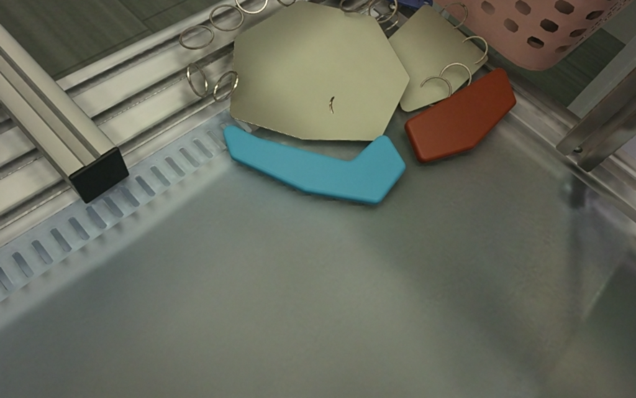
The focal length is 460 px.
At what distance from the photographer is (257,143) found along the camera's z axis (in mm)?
295

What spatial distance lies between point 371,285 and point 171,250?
0.118m

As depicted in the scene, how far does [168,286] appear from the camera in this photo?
9.98 inches

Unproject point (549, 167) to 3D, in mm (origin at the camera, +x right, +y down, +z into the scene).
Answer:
(167, -23, 332)

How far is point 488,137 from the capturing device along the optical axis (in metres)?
0.337

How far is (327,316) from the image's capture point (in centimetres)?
25.8

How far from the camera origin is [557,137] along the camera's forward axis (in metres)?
0.349

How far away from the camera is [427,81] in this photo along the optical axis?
34.6cm

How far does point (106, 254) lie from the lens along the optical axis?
10.12 inches

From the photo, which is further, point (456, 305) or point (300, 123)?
point (300, 123)

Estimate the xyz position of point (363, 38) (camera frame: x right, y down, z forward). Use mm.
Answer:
(34, -118, 339)

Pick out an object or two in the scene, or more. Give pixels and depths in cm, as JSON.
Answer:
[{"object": "large beige panel", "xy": [346, 79], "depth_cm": 32.4}, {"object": "small beige panel", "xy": [428, 68], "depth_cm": 35.0}]

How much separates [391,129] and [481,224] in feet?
0.295

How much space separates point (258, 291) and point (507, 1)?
0.913 feet

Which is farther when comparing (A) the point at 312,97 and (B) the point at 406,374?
(A) the point at 312,97

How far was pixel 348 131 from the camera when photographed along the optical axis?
309 millimetres

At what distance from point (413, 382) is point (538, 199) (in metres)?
0.157

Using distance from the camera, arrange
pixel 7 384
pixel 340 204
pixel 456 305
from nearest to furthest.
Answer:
pixel 7 384, pixel 456 305, pixel 340 204
